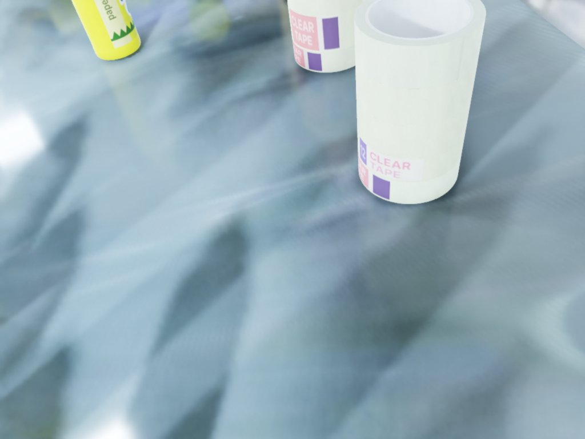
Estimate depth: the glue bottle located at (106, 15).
31.6 centimeters
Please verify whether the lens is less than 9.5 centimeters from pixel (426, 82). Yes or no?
no
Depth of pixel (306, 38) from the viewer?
28.5 centimeters
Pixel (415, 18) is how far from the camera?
19.8 centimeters
